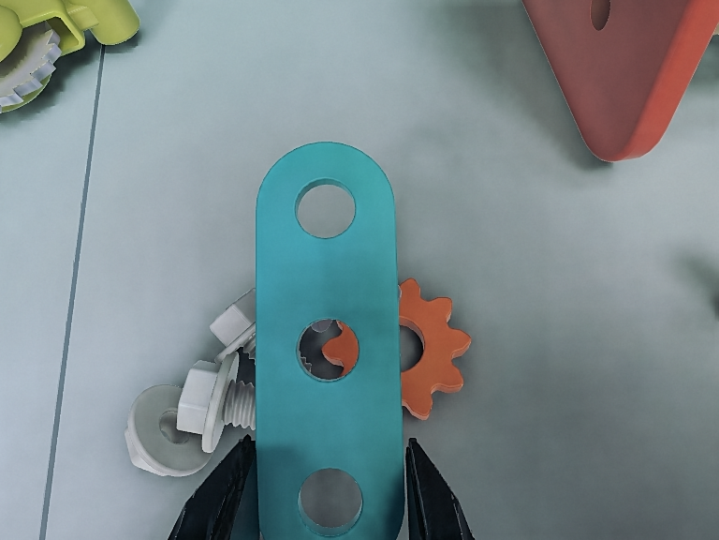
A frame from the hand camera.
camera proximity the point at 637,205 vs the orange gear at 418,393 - the orange gear at 418,393
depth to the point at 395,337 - 12cm
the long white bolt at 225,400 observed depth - 16cm
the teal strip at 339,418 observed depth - 12cm
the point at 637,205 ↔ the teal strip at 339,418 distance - 17cm
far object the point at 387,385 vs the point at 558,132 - the point at 558,132
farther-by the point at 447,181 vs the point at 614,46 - 3cm
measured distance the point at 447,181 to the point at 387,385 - 13cm
